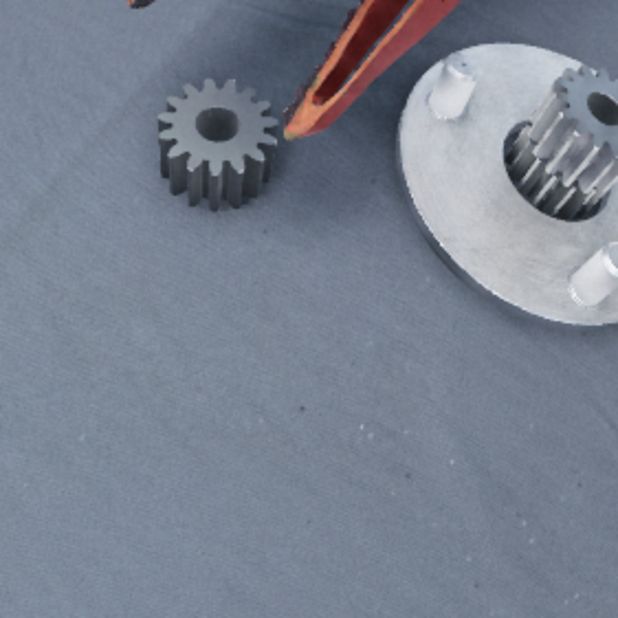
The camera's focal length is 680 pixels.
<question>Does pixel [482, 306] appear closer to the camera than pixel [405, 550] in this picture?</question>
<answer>nope</answer>
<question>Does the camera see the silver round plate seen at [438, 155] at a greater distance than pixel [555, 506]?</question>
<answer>yep</answer>
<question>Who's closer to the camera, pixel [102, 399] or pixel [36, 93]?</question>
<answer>pixel [102, 399]</answer>
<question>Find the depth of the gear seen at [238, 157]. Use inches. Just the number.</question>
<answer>8.8</answer>
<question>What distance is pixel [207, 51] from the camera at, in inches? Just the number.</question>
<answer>10.7</answer>
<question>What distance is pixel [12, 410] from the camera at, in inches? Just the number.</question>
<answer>8.1</answer>
